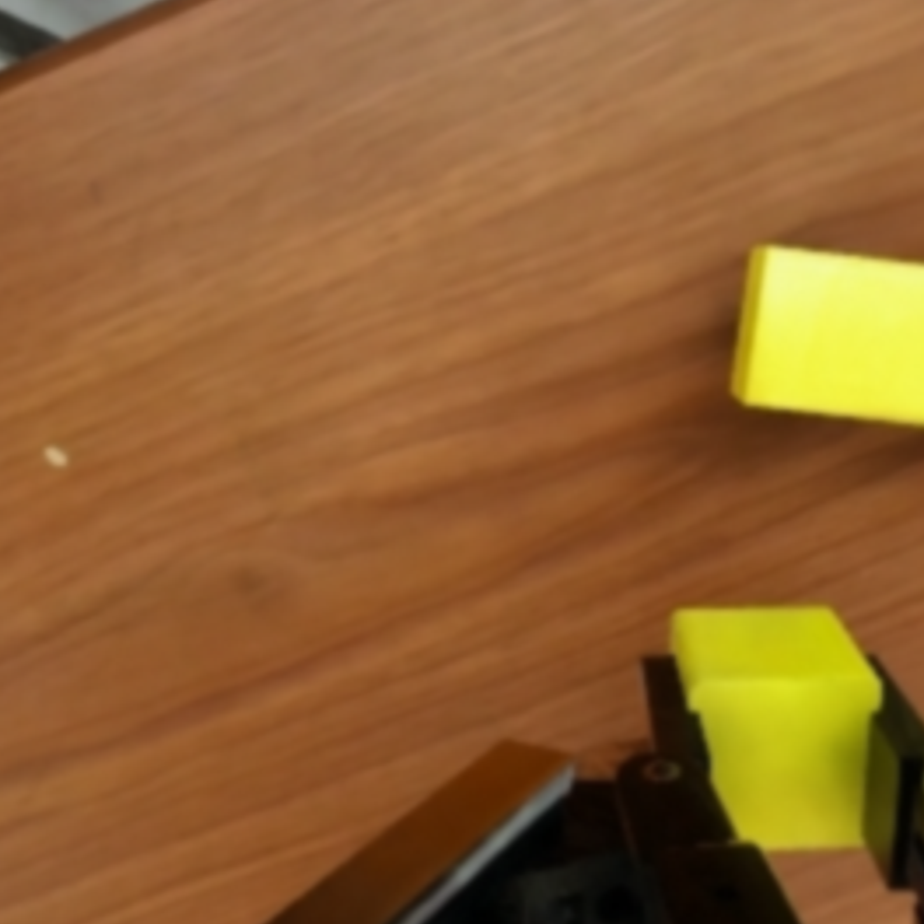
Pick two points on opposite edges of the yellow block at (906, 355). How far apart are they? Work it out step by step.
Real span ≈ 2.9 cm
Edge pixels: (899, 422), (918, 263)
Apparent span = √((918 − 899)² + (422 − 263)²) = 160 px
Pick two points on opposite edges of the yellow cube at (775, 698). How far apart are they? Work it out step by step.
Real span ≈ 3.9 cm
Edge pixels: (775, 609), (775, 849)
Apparent span = 849 − 609 = 240 px
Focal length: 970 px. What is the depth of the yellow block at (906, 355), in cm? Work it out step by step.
Depth = focal length × real span / apparent span = 970 × 2.9 / 160 = 17.6 cm
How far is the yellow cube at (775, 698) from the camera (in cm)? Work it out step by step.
Depth = focal length × real span / apparent span = 970 × 3.9 / 240 = 15.8 cm
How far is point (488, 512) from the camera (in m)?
0.23
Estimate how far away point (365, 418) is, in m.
0.22
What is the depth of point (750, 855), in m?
0.10
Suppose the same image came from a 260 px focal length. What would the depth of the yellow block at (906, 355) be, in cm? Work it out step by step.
Depth = focal length × real span / apparent span = 260 × 2.9 / 160 = 4.7 cm
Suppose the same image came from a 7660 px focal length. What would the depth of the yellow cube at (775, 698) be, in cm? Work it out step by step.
Depth = focal length × real span / apparent span = 7660 × 3.9 / 240 = 124.5 cm
